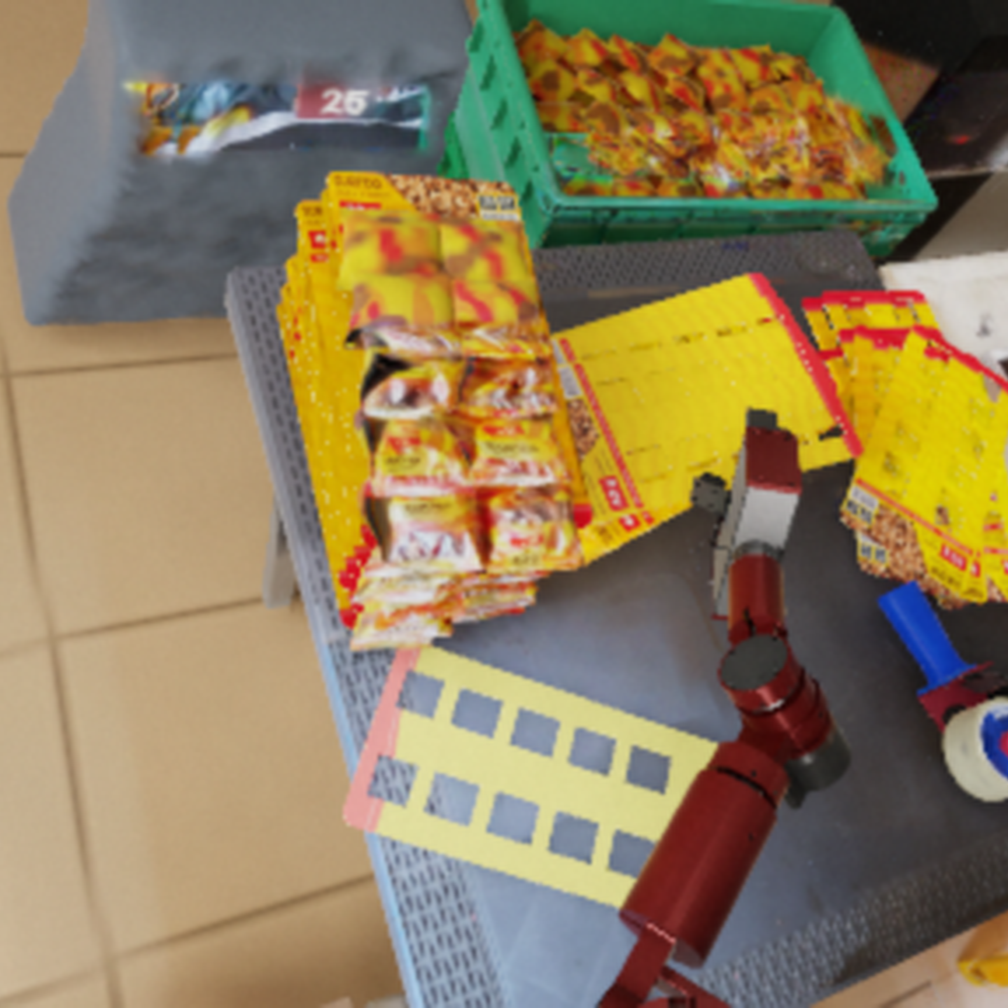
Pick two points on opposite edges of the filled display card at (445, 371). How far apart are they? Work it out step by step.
True span ≈ 15.4 cm
Edges: (357, 380), (555, 361)
Apparent span = √((555 − 357)² + (380 − 361)²) = 199 px
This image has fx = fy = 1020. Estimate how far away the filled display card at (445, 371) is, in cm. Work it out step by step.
Depth = focal length × true span / apparent span = 1020 × 15.4 / 199 = 78.9 cm
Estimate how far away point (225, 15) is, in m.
1.429
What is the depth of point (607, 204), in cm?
123.7
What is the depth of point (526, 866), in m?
0.843
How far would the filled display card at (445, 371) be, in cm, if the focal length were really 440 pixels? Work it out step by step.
Depth = focal length × true span / apparent span = 440 × 15.4 / 199 = 34.1 cm
